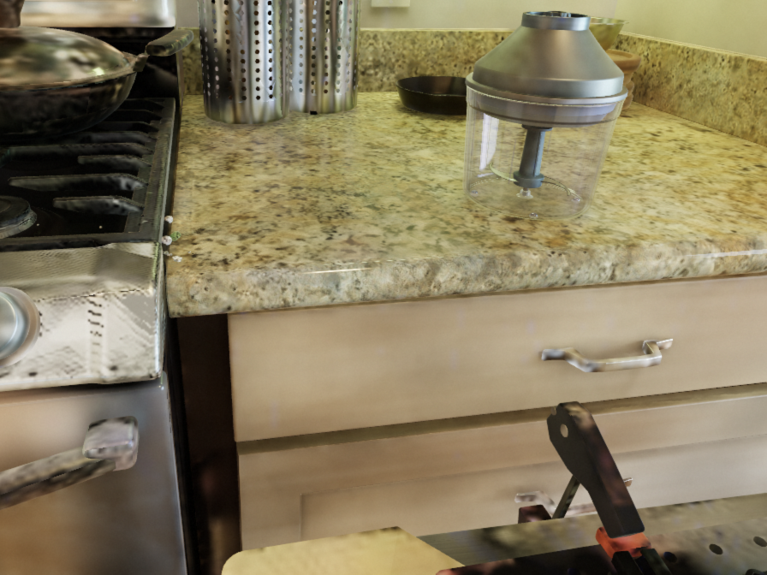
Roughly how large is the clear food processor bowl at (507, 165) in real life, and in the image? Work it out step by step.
Actual span ~ 11.9 cm
Edge pixels: (464, 149), (604, 161)
Span in pixels = sqrt((604 - 464)**2 + (161 - 149)**2) = 141 px
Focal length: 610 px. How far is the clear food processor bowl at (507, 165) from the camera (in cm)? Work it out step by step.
Distance = focal length * actual span / span in pixels = 610 * 11.9 / 141 = 51.5 cm
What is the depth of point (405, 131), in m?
0.818
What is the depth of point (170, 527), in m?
0.459
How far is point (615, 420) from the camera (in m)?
0.604
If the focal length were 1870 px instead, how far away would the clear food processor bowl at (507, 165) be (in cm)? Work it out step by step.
Distance = focal length * actual span / span in pixels = 1870 * 11.9 / 141 = 157.8 cm
